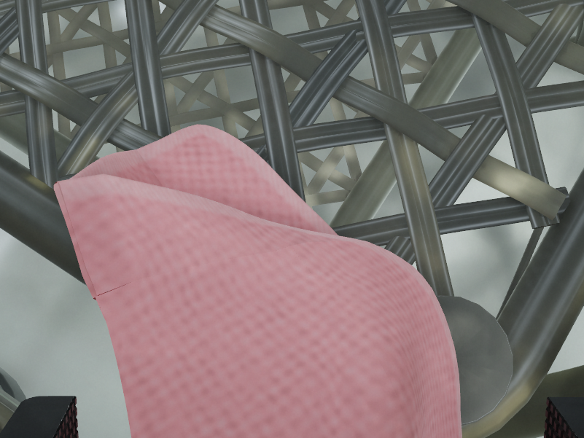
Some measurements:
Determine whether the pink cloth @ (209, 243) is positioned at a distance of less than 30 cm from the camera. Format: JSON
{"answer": true}
